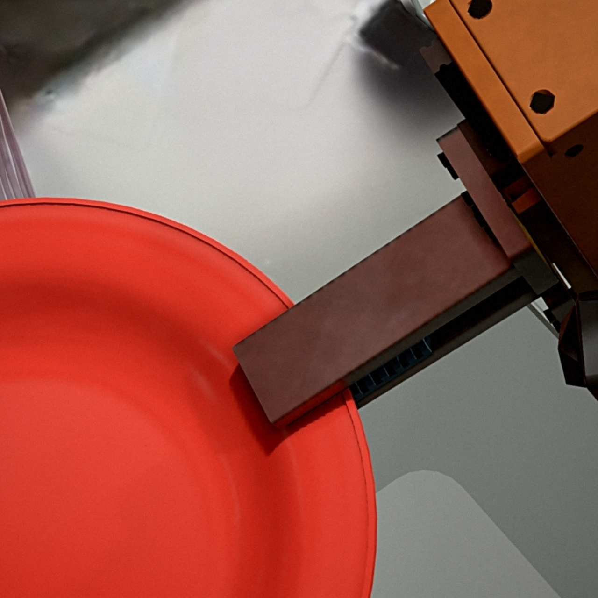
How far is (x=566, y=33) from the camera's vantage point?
386 mm

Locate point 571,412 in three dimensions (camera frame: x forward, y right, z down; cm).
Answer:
(105.3, 15.2, 6.3)

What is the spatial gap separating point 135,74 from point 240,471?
650 mm

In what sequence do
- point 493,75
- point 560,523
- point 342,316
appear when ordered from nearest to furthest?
1. point 493,75
2. point 342,316
3. point 560,523

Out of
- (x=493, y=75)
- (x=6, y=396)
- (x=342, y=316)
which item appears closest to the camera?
(x=493, y=75)

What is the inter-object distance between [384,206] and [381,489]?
232mm

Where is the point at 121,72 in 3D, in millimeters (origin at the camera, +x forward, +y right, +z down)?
(1097, -103, -131)

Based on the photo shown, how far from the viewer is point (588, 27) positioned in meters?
0.385

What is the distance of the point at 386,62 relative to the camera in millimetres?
1103

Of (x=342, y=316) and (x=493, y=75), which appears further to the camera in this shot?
(x=342, y=316)

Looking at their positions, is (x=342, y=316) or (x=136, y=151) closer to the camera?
(x=342, y=316)

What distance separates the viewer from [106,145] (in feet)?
3.514

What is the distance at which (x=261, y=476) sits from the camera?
47.0 cm

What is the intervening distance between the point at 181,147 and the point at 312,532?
2.092ft

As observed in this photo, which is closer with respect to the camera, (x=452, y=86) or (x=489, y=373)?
(x=452, y=86)

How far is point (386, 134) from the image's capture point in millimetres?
1077

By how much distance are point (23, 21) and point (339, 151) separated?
20.7 centimetres

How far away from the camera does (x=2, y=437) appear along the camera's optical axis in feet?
1.620

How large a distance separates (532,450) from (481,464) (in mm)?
74

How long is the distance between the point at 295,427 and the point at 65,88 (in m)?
0.658

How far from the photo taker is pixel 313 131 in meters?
1.078

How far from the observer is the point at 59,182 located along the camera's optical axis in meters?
1.058

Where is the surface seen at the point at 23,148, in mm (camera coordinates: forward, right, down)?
(1069, -156, -85)
